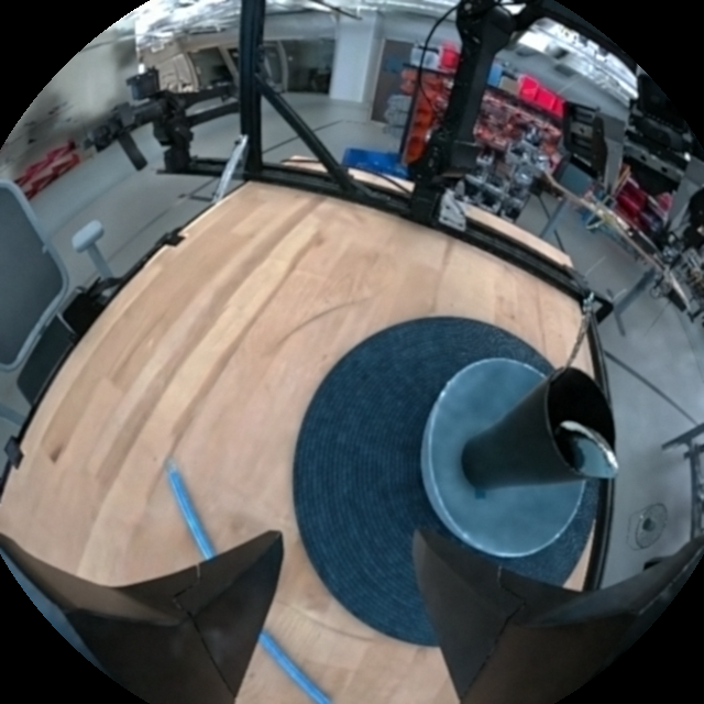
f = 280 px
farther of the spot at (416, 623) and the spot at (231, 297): the spot at (231, 297)
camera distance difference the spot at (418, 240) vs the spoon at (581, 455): 31.7 centimeters
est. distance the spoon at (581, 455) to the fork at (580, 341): 6.2 centimeters
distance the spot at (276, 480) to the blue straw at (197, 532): 8.8 centimeters
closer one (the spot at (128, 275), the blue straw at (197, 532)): the blue straw at (197, 532)
